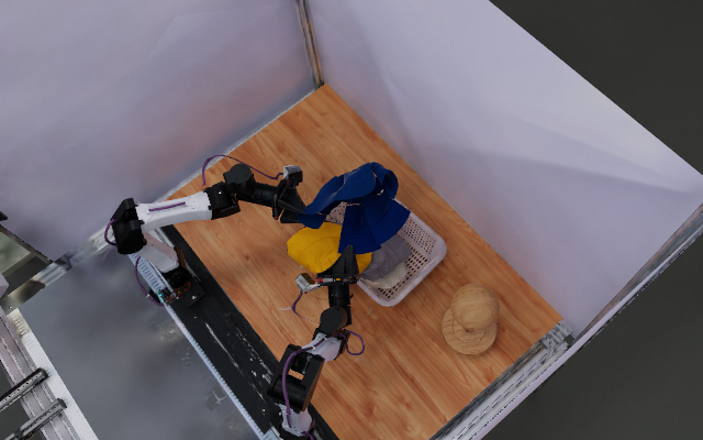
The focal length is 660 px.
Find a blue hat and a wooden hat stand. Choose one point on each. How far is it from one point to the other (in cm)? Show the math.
Blue hat: at (371, 220), depth: about 166.9 cm
Wooden hat stand: at (472, 318), depth: about 169.0 cm
Difference in the image plane: about 36.0 cm
Depth difference = 169.0 - 166.9 = 2.1 cm
Distance = sqrt(difference in the image plane^2 + depth difference^2) = sqrt(36.0^2 + 2.1^2) = 36.1 cm
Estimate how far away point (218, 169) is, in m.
2.186
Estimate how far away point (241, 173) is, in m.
1.646
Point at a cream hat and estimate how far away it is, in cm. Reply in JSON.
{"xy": [400, 272], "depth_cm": 194.3}
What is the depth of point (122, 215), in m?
1.641
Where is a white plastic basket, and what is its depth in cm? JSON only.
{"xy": [436, 256], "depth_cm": 192.9}
